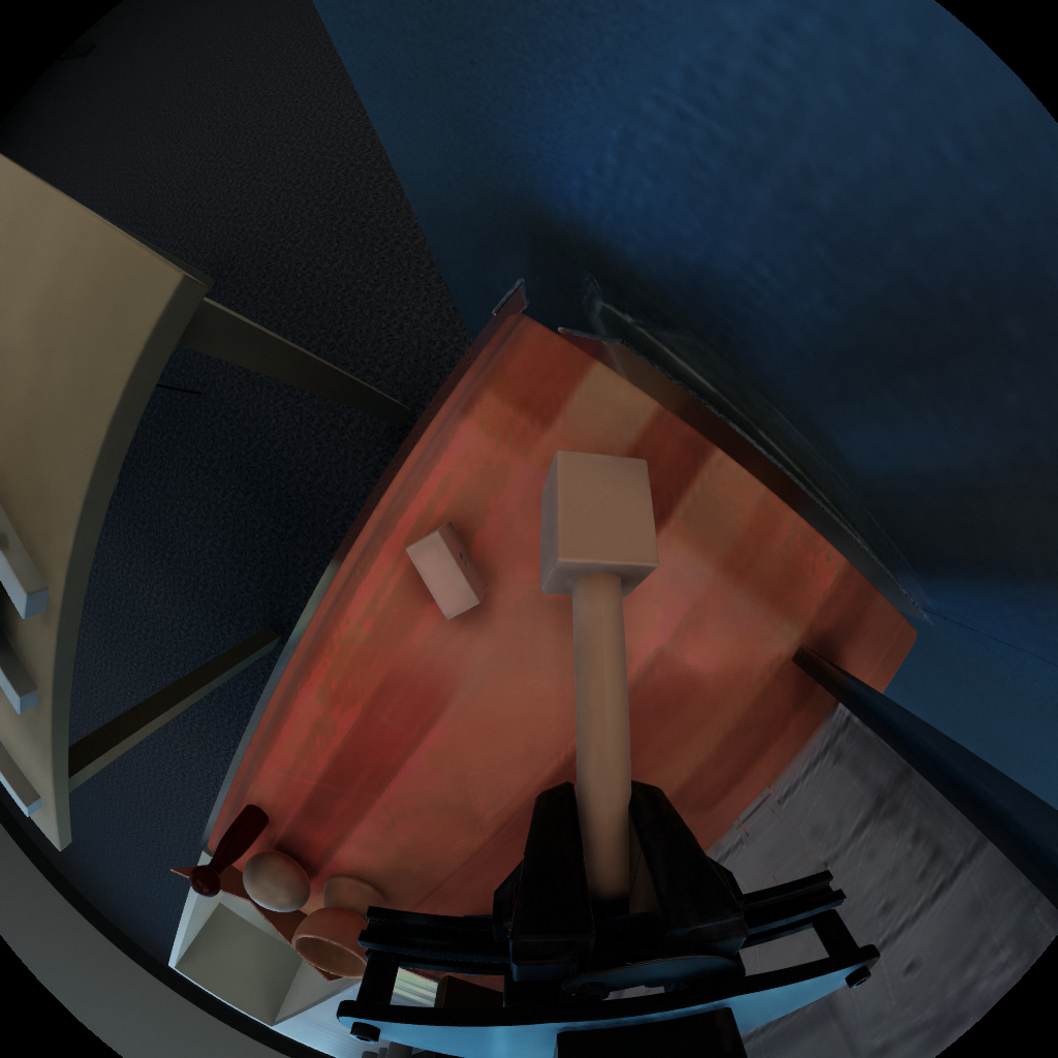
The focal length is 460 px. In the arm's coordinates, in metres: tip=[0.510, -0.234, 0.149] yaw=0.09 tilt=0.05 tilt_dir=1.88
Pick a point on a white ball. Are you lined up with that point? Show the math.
White ball: at (275, 871)
Where the gripper would land: (573, 683)
Gap right in the image ≈ -0.159 m
Gap up in the image ≈ -0.121 m
Image right, in the arm's axes = (cos(yaw), sin(yaw)) = (cos(0.09), sin(0.09)) = (0.996, 0.090)
Image up, in the arm's axes = (-sin(yaw), cos(yaw)) = (-0.090, 0.996)
Move = gap right × image right + gap up × image up = -0.159 × (0.996, 0.090) + (-0.121) × (-0.090, 0.996) = (-0.147, -0.135) m
Goal = tip + move = (0.510, -0.234) + (-0.147, -0.135) = (0.363, -0.369) m
Distance to move = √((-0.147)² + (-0.135)²) = 0.200 m
Lined up (within 0.02 m)? 0.200 ≥ 0.02, so no
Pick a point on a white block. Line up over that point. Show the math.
White block: at (452, 589)
Where the gripper would land: (573, 683)
Gap right in the image ≈ -0.045 m
Gap up in the image ≈ 0.048 m
Image right, in the arm's axes = (cos(yaw), sin(yaw)) = (cos(0.09), sin(0.09)) = (0.996, 0.090)
Image up, in the arm's axes = (-sin(yaw), cos(yaw)) = (-0.090, 0.996)
Move = gap right × image right + gap up × image up = -0.045 × (0.996, 0.090) + 0.048 × (-0.090, 0.996) = (-0.049, 0.044) m
Goal = tip + move = (0.510, -0.234) + (-0.049, 0.044) = (0.461, -0.190) m
Distance to move = √((-0.049)² + 0.044²) = 0.066 m
Lined up before the move (within 0.02 m)? 0.066 ≥ 0.02, so no
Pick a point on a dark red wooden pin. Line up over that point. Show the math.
Dark red wooden pin: at (250, 822)
Where the gripper would land: (573, 683)
Gap right in the image ≈ -0.172 m
Gap up in the image ≈ -0.096 m
Image right, in the arm's axes = (cos(yaw), sin(yaw)) = (cos(0.09), sin(0.09)) = (0.996, 0.090)
Image up, in the arm's axes = (-sin(yaw), cos(yaw)) = (-0.090, 0.996)
Move = gap right × image right + gap up × image up = -0.172 × (0.996, 0.090) + (-0.096) × (-0.090, 0.996) = (-0.163, -0.111) m
Goal = tip + move = (0.510, -0.234) + (-0.163, -0.111) = (0.347, -0.345) m
Distance to move = √((-0.163)² + (-0.111)²) = 0.197 m
Lined up before the move (within 0.02 m)? 0.197 ≥ 0.02, so no
